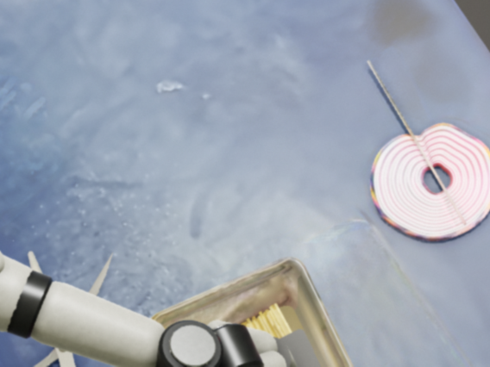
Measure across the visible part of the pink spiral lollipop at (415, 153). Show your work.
Real size ~ 12.7 cm
Endpoints: (376, 207), (437, 124)
Size in the image = sqrt((437 - 376)**2 + (207 - 124)**2) = 103 px
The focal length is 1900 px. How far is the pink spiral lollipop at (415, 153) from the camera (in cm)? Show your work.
Depth = focal length * real size / size in the image = 1900 * 12.7 / 103 = 234.3 cm
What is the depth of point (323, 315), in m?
2.073
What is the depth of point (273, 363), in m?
1.945
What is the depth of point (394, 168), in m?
2.253
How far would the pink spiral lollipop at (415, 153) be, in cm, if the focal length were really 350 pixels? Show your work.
Depth = focal length * real size / size in the image = 350 * 12.7 / 103 = 43.2 cm
